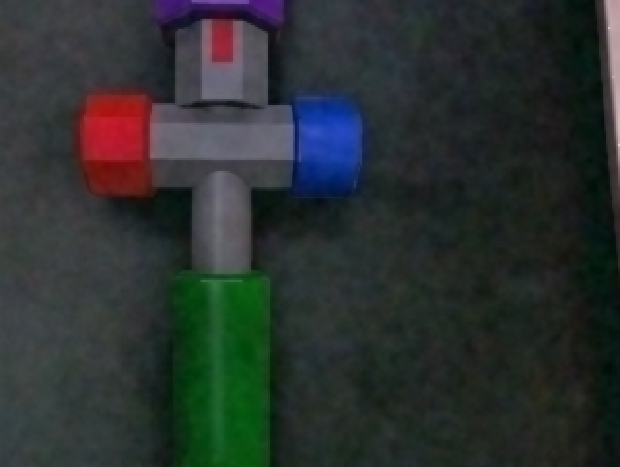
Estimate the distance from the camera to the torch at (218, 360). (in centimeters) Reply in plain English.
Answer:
The torch at (218, 360) sits about 8.6 cm away.
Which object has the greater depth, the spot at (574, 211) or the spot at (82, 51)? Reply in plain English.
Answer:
The spot at (574, 211) sits farther back.
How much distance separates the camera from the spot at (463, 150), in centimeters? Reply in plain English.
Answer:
Somewhere near 11.9 cm.
